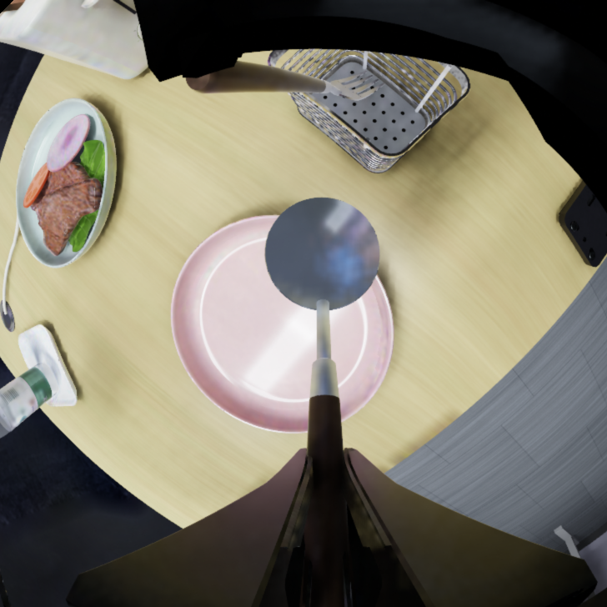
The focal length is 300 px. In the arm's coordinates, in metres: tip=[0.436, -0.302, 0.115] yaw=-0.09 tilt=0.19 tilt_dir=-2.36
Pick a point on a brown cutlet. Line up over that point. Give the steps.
Brown cutlet: at (60, 221)
Going straight down, the gripper lands at: (346, 301)
Offset right in the picture ≈ -0.327 m
Offset up in the picture ≈ 0.099 m
Picture right, in the arm's axes = (cos(yaw), sin(yaw)) = (cos(-0.09), sin(-0.09)) = (0.996, -0.090)
Picture up, in the arm's axes = (-sin(yaw), cos(yaw)) = (0.090, 0.996)
Move = offset right × picture right + offset up × picture up = -0.327 × (0.996, -0.090) + 0.099 × (0.090, 0.996) = (-0.317, 0.128) m
Target = tip + move = (0.436, -0.302) + (-0.317, 0.128) = (0.119, -0.174) m
Length of the move = √((-0.317)² + 0.128²) = 0.342 m
Lined up before the move (within 0.02 m)? 0.342 ≥ 0.02, so no
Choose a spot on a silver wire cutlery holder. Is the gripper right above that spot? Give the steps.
Silver wire cutlery holder: at (366, 126)
Going straight down, the gripper lands at: (346, 301)
Offset right in the picture ≈ 0.014 m
Offset up in the picture ≈ 0.154 m
Picture right, in the arm's axes = (cos(yaw), sin(yaw)) = (cos(-0.09), sin(-0.09)) = (0.996, -0.090)
Picture up, in the arm's axes = (-sin(yaw), cos(yaw)) = (0.090, 0.996)
Move = offset right × picture right + offset up × picture up = 0.014 × (0.996, -0.090) + 0.154 × (0.090, 0.996) = (0.028, 0.152) m
Target = tip + move = (0.436, -0.302) + (0.028, 0.152) = (0.464, -0.150) m
Length of the move = √(0.028² + 0.152²) = 0.155 m
Lined up (within 0.02 m)? 0.155 ≥ 0.02, so no
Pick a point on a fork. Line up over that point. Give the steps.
Fork: at (251, 77)
Going straight down, the gripper lands at: (346, 301)
Offset right in the picture ≈ -0.031 m
Offset up in the picture ≈ 0.129 m
Picture right, in the arm's axes = (cos(yaw), sin(yaw)) = (cos(-0.09), sin(-0.09)) = (0.996, -0.090)
Picture up, in the arm's axes = (-sin(yaw), cos(yaw)) = (0.090, 0.996)
Move = offset right × picture right + offset up × picture up = -0.031 × (0.996, -0.090) + 0.129 × (0.090, 0.996) = (-0.019, 0.131) m
Target = tip + move = (0.436, -0.302) + (-0.019, 0.131) = (0.417, -0.171) m
Length of the move = √((-0.019)² + 0.131²) = 0.132 m
Lined up before the move (within 0.02 m)? 0.132 ≥ 0.02, so no
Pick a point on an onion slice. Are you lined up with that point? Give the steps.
Onion slice: at (62, 151)
Going straight down, the gripper lands at: (346, 301)
Offset right in the picture ≈ -0.329 m
Offset up in the picture ≈ 0.187 m
Picture right, in the arm's axes = (cos(yaw), sin(yaw)) = (cos(-0.09), sin(-0.09)) = (0.996, -0.090)
Picture up, in the arm's axes = (-sin(yaw), cos(yaw)) = (0.090, 0.996)
Move = offset right × picture right + offset up × picture up = -0.329 × (0.996, -0.090) + 0.187 × (0.090, 0.996) = (-0.311, 0.216) m
Target = tip + move = (0.436, -0.302) + (-0.311, 0.216) = (0.125, -0.086) m
Length of the move = √((-0.311)² + 0.216²) = 0.379 m
Lined up (within 0.02 m)? 0.379 ≥ 0.02, so no
